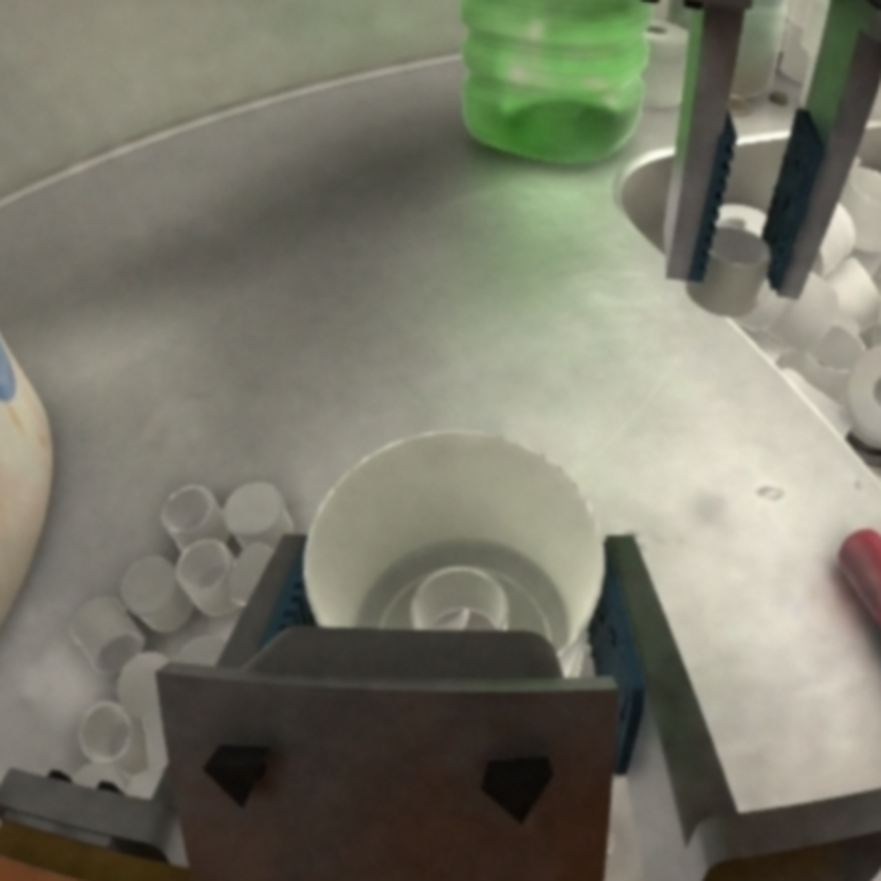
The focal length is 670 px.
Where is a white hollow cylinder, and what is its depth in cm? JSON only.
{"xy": [439, 542], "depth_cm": 17.1}
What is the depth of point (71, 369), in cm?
27.0
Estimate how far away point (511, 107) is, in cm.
33.7
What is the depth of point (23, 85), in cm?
34.2
